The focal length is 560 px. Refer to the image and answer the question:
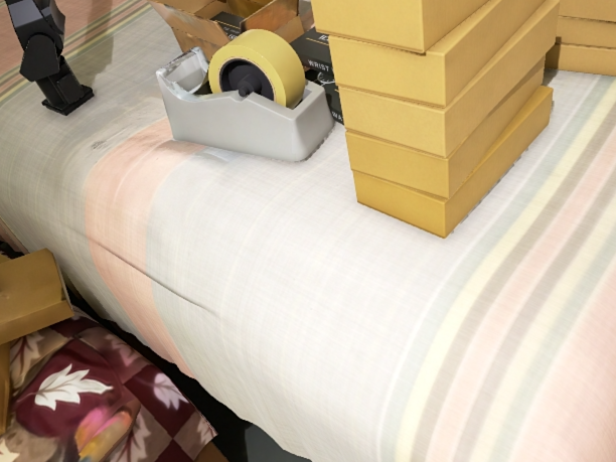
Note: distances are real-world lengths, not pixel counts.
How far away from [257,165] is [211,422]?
862 mm

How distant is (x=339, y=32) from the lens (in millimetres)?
445

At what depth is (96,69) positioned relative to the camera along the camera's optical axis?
985 millimetres

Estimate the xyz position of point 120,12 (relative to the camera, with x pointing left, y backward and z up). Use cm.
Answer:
(38.7, -115.1, 45.1)

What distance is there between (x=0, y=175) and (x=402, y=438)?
780 millimetres

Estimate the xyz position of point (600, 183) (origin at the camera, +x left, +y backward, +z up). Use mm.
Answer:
(-284, -544, 46)

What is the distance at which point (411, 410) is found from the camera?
1.541 ft

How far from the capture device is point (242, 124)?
0.659 metres

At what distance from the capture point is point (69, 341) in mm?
861

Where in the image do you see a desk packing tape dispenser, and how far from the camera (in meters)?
(298,132), 0.635 meters

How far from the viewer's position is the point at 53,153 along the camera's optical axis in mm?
838

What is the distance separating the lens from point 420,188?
1.645ft

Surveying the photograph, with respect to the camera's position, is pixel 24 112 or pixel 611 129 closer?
pixel 611 129

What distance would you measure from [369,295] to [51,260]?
629 mm

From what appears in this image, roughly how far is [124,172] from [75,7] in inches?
28.24

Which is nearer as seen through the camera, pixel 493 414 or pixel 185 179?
pixel 493 414

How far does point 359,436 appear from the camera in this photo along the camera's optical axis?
20.36 inches

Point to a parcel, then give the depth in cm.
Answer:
(20, 308), 83.9 cm
